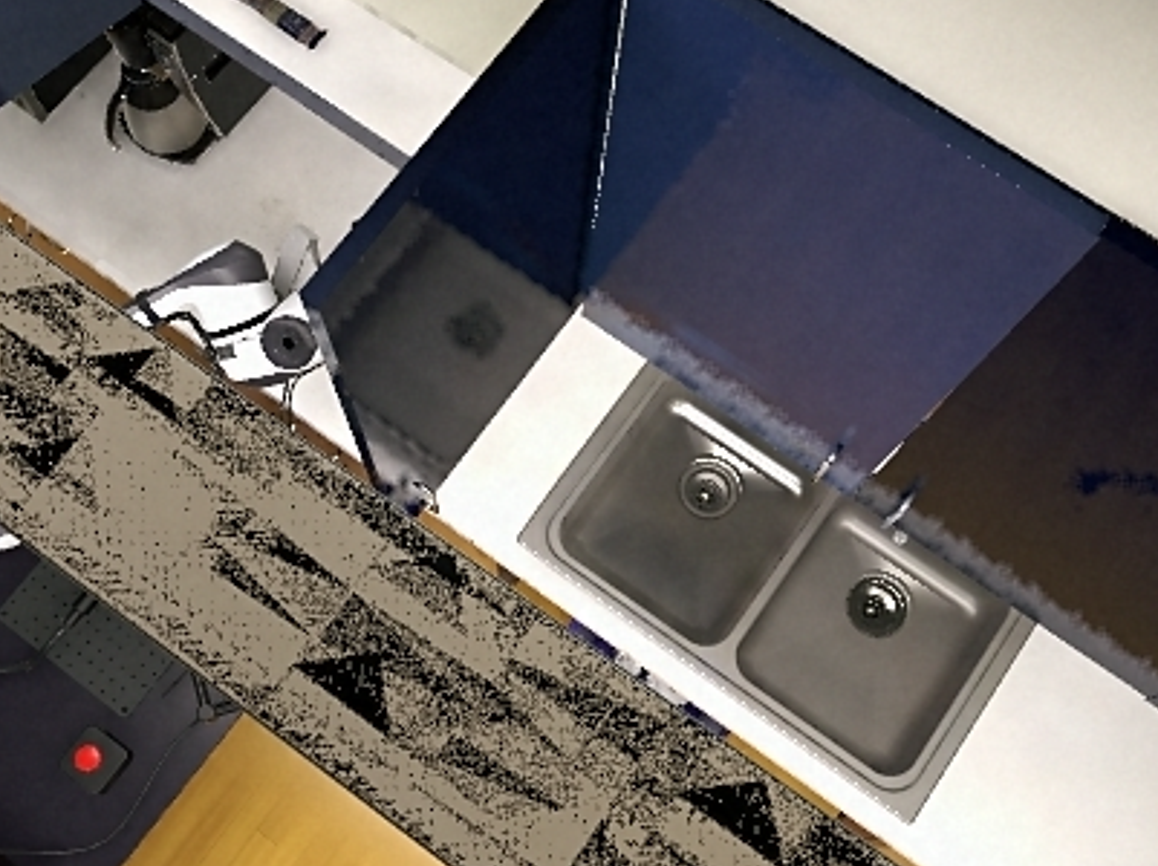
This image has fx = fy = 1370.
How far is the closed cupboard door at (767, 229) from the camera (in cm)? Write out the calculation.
Physical span ≈ 45.0 cm
Endpoints: (606, 130), (979, 360)
Apparent span = sqrt((979 - 606)^2 + (360 - 130)^2) = 438 px
Distance from the camera = focal length * physical span / apparent span = 1370 * 45.0 / 438 = 140.8 cm
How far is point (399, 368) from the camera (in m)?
1.363
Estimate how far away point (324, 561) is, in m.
0.656
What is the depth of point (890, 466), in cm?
170.8
